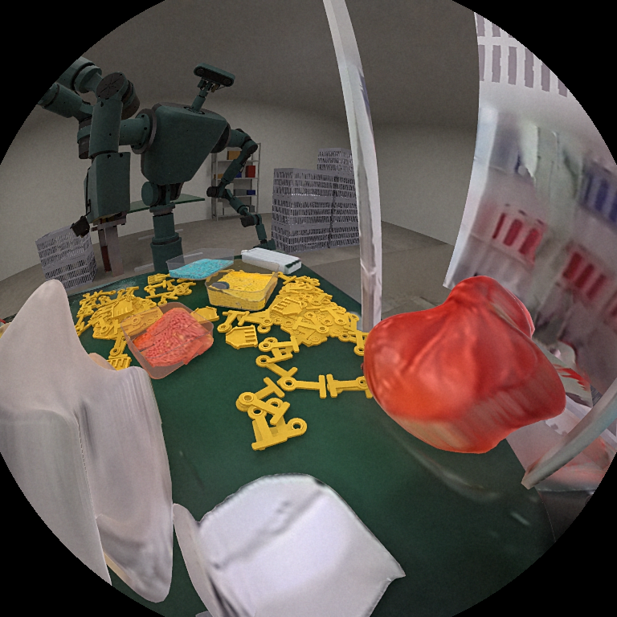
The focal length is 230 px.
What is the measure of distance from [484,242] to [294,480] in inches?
16.79

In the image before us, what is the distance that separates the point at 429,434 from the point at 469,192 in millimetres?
367

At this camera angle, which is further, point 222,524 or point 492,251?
point 492,251

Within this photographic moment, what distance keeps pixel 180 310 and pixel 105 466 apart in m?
0.299

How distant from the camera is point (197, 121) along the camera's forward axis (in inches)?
22.11

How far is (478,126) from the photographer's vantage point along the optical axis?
0.222 metres

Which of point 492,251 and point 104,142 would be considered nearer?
point 104,142

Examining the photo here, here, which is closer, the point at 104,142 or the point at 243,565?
the point at 243,565

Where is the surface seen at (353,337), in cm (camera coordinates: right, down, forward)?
(6.8, 4.3, 35.1)

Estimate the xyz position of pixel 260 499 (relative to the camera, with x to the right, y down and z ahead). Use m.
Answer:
(-0.040, 0.161, 0.149)

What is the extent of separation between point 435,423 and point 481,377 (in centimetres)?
5.8

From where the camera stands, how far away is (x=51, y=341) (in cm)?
8.3

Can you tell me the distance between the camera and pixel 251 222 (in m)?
1.102

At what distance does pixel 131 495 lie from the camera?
0.078 meters

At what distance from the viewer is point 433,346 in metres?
0.200

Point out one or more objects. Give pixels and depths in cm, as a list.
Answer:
- yellow t-shaped link [332,387]: 26.2 cm
- red plastic bag [483,361]: 16.7 cm
- white folded packet [296,570]: 9.5 cm

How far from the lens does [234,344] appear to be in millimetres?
313

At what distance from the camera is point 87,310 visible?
0.334m
